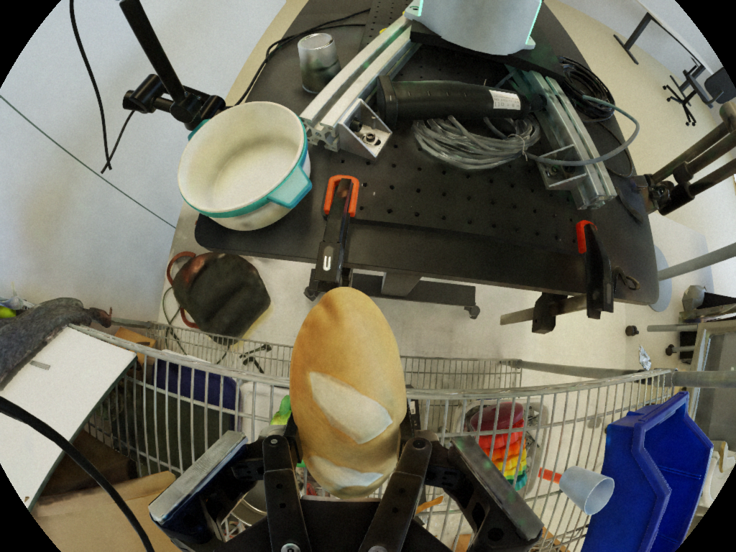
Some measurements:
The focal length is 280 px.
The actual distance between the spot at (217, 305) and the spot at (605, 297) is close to one hundred two centimetres.
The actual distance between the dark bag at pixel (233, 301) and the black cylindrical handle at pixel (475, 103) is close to ninety-one centimetres.
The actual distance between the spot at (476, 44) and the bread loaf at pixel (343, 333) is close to thirty-five centimetres.
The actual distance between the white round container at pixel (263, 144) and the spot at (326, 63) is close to twelve centimetres.
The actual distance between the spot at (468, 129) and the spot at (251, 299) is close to eighty-four centimetres.
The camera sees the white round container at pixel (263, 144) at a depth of twenty-eight centimetres.
